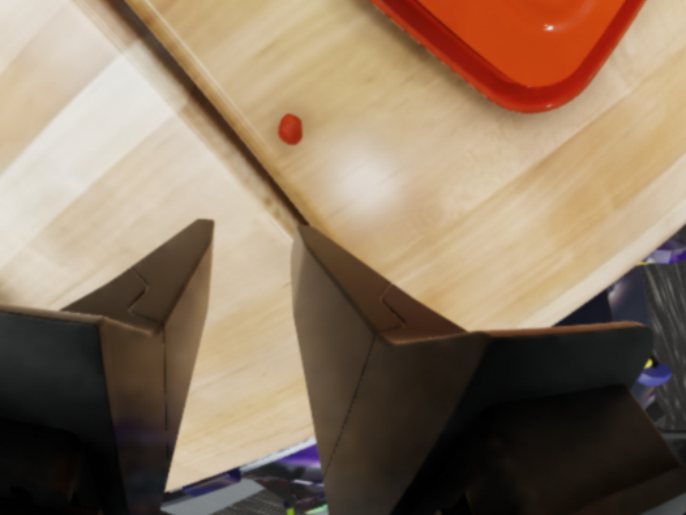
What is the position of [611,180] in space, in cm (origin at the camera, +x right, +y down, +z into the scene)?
(12.4, -3.0, 18.8)

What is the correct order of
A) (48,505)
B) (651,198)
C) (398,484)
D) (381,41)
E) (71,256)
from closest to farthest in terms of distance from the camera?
(48,505) < (398,484) < (381,41) < (71,256) < (651,198)

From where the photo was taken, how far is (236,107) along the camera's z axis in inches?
5.61

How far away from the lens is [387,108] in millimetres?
153

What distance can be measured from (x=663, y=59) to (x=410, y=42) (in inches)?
4.85

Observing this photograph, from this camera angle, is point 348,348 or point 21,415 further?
point 348,348

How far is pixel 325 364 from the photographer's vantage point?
0.084m

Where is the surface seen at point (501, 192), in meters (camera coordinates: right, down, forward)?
(0.064, -0.024, 0.180)

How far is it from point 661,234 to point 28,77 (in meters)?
0.298

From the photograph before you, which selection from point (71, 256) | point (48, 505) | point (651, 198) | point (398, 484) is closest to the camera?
point (48, 505)

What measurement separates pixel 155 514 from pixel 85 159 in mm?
123

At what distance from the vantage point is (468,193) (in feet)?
0.581

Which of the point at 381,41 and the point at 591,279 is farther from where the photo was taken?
the point at 591,279

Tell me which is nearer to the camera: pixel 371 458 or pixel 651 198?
pixel 371 458

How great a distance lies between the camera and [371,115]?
0.153m

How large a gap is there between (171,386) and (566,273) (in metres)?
0.199

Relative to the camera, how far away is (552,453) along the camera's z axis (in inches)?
1.65

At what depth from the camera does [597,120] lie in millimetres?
170

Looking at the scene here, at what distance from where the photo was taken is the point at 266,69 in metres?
0.138

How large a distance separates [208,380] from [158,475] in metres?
0.151

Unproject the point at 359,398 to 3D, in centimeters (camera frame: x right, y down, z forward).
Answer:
(0.3, 2.1, 6.9)

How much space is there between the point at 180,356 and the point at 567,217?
17.9 cm

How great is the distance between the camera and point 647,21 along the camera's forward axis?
150mm
